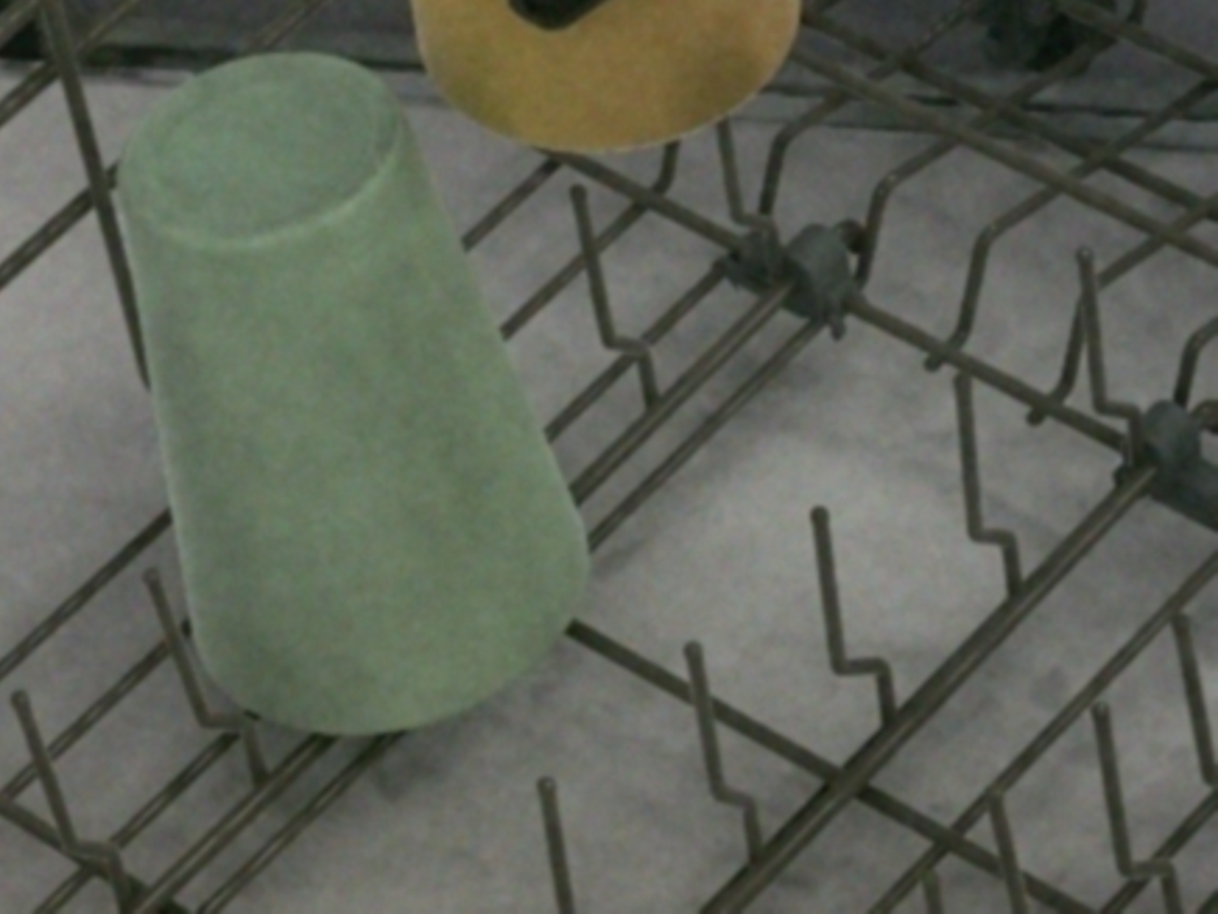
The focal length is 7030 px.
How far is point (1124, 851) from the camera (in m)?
1.395
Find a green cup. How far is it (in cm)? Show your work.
Position in the image: (375, 336)
Edge pixels: (295, 53), (414, 726)
Size in pixels = sqrt((414 - 295)^2 + (726 - 53)^2) = 683 px
True size ≈ 14.7 cm
Depth = focal length * true size / size in pixels = 7030 * 14.7 / 683 = 151.3 cm
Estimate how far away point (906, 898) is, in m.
1.496
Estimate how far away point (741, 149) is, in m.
1.664
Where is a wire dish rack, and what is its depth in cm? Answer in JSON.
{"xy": [1065, 4], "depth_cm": 162.9}
